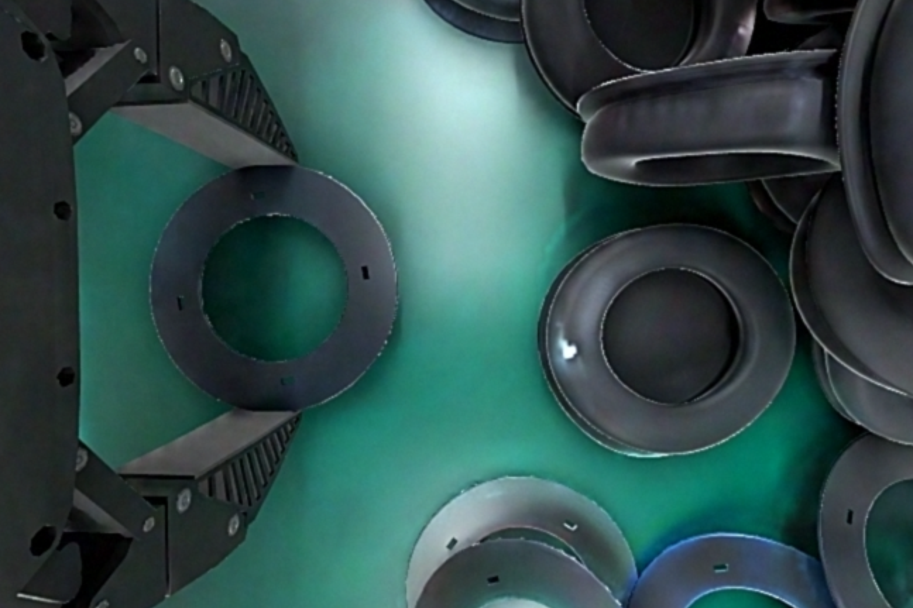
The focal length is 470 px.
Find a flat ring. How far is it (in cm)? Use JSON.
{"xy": [840, 487], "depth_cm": 18.0}
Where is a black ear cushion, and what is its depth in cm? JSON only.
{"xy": [710, 119], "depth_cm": 12.1}
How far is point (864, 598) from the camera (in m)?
0.169
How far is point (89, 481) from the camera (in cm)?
8.9
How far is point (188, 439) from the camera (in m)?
0.150
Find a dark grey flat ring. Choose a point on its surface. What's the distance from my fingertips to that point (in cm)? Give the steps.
Where the fingertips would meet: at (286, 287), depth ≈ 20.4 cm
Dark grey flat ring: at (174, 332), depth ≈ 18.2 cm
Forward = object depth - fingertip depth = 18.2 - 20.4 = -2.2 cm
Right of the fingertips ≈ -3.6 cm
Down from the fingertips ≈ 1.7 cm
Distance = sqrt(forward^2 + right^2 + down^2) = sqrt((-2.2)^2 + (-3.6)^2 + 1.7^2) = 4.5 cm
